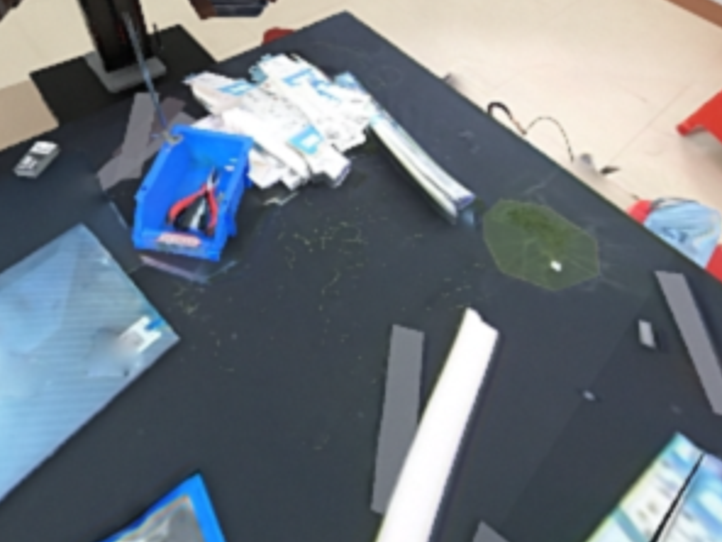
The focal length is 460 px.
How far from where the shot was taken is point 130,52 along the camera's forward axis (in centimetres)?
119.9

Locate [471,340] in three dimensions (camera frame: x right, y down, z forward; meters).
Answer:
(0.151, 0.073, 0.673)

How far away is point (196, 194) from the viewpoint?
687 mm

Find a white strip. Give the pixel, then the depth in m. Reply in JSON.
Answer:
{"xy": [452, 396], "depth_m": 0.640}

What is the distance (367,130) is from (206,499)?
0.568 meters

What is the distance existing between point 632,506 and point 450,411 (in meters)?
0.222

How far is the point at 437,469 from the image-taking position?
606 mm

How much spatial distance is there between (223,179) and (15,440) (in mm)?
393

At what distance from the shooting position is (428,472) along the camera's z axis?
1.978ft

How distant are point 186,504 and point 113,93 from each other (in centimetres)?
110.8

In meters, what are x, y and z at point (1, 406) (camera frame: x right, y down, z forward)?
(-0.399, 0.130, 0.564)

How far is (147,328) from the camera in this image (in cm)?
61.7

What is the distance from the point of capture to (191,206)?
0.675 meters

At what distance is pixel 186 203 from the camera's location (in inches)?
26.75

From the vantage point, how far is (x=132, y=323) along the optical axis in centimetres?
61.7
